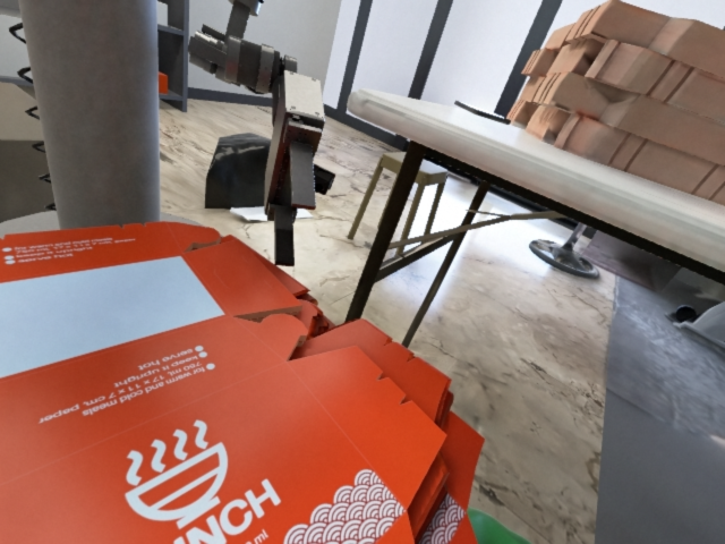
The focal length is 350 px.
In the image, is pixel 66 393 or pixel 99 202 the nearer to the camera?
pixel 66 393

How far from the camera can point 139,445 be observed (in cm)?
21.4

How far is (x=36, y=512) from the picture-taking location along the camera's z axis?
176 millimetres

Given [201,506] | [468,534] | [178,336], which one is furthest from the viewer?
[178,336]

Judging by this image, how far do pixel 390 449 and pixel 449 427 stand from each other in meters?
0.090

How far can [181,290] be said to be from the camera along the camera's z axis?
0.337 m

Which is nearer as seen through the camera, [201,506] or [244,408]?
[201,506]

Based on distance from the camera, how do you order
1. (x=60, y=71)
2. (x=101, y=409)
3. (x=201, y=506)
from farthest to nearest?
(x=60, y=71) → (x=101, y=409) → (x=201, y=506)

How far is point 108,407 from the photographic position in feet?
0.747

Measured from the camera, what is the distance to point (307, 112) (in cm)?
38.2

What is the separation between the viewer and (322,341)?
0.349m

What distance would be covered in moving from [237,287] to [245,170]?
146.2 cm

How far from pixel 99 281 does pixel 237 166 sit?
1.452 m

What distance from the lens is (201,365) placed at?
10.76 inches

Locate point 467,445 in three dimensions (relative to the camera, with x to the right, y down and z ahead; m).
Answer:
(0.094, 0.155, 0.314)

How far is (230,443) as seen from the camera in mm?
230

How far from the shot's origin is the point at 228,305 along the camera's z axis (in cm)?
33.8

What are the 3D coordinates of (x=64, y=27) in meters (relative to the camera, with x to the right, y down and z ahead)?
(-0.381, -0.312, 0.448)

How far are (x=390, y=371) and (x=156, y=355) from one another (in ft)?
0.654

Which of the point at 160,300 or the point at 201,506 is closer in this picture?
the point at 201,506

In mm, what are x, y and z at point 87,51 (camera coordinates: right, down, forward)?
(-365, -293, 467)

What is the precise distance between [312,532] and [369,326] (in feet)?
0.670

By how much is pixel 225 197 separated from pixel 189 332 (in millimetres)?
1462
